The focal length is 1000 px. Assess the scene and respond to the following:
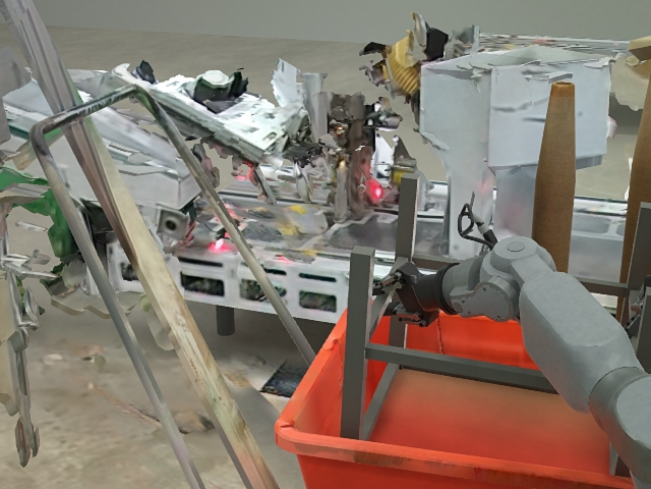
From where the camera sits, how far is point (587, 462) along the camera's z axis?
1428 mm

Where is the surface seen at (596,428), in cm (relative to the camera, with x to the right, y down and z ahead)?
(41.0, 27.8, 151.3)

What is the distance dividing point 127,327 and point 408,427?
0.439 meters

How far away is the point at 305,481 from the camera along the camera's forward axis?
135.9 centimetres

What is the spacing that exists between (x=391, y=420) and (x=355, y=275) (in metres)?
0.344

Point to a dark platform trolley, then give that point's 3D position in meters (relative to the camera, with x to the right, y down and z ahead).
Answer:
[178, 444], at (-0.211, 0.287, 1.437)

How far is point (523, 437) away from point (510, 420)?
0.158ft

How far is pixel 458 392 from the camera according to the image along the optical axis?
62.74 inches

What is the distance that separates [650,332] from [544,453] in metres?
0.335

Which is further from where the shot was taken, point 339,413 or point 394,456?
point 339,413

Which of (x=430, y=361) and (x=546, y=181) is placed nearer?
(x=430, y=361)

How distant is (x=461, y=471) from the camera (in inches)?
49.15

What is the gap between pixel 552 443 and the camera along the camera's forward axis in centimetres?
146.9

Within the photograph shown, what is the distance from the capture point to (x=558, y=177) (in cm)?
170.5

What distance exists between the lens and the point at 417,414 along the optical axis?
1528mm

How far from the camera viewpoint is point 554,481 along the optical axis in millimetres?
1219

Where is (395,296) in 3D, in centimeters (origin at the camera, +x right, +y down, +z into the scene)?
(11.2, 8.4, 161.1)

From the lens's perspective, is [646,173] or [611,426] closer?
[611,426]
